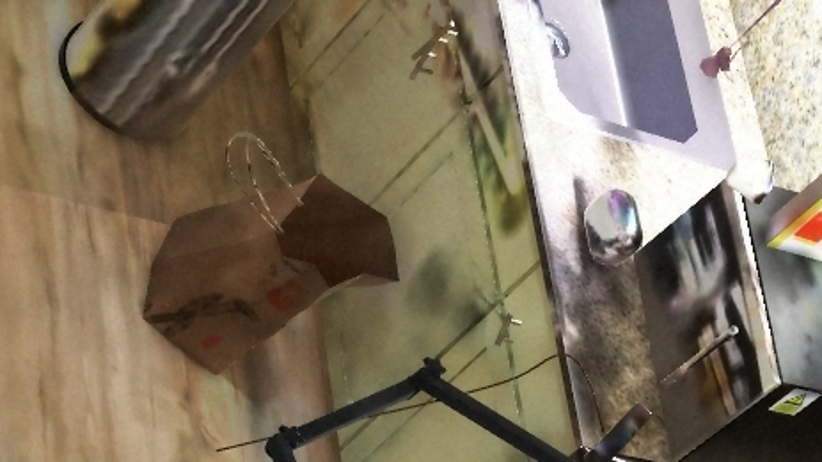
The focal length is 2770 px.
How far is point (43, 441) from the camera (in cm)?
508.7
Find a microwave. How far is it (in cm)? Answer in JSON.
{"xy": [730, 350], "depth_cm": 470.2}
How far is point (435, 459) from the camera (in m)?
5.09
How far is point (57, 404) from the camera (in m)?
5.15
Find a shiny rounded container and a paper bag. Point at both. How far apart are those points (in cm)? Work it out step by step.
Shiny rounded container: at (608, 228), depth ≈ 488.3 cm
Paper bag: at (316, 249), depth ≈ 543.9 cm
Offset across the image ≈ 57.6 cm
Depth offset = 543.9 − 488.3 = 55.6 cm
Distance = √(offset across the image² + depth offset²) = √(57.6² + 55.6²) = 80.1 cm
